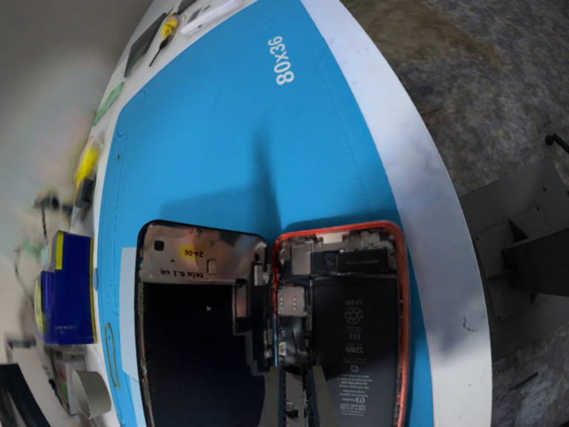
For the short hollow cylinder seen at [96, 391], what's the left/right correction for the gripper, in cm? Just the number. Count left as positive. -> 26.4
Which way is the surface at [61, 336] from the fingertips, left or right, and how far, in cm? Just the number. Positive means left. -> 30.5
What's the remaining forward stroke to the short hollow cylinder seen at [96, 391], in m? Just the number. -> 0.072
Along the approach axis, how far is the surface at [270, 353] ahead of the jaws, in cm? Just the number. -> 2.2
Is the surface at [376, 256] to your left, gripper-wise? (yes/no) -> No.
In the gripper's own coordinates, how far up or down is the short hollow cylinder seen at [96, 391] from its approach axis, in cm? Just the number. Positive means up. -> -18.0
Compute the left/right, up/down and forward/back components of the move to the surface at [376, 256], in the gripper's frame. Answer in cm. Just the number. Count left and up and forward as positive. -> -4.0, 5.7, 2.7
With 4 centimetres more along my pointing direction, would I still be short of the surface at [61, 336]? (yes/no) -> Yes.
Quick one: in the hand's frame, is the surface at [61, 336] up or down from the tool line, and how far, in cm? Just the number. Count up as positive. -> -10.2
